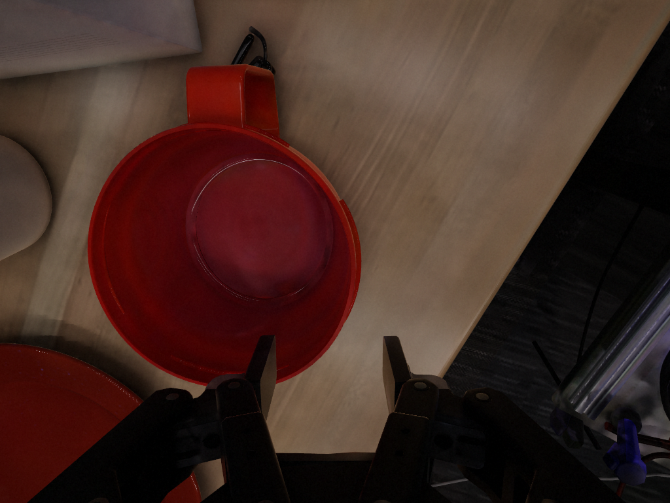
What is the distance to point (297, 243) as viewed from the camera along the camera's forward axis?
31.7 centimetres

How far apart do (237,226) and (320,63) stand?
11.4cm

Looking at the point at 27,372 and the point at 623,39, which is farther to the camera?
the point at 27,372

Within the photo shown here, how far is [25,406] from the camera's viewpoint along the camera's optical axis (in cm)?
37.9

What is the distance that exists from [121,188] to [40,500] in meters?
0.17

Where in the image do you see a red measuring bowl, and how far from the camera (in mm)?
(199, 270), 325 mm

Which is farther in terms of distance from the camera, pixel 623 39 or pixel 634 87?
pixel 634 87

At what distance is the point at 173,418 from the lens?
0.14 m

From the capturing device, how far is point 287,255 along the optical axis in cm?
31.9

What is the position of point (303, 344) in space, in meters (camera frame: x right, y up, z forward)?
(-0.018, -0.052, 0.276)

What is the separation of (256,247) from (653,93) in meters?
1.22

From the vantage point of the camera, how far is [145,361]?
0.36m

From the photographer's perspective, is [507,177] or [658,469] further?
[658,469]

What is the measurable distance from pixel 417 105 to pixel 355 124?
0.04 meters

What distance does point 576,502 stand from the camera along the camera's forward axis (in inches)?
4.30

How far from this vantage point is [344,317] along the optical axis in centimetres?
24.0

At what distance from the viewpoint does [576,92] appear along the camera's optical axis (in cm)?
27.5

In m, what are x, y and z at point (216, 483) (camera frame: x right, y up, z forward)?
(-0.093, -0.181, 0.379)
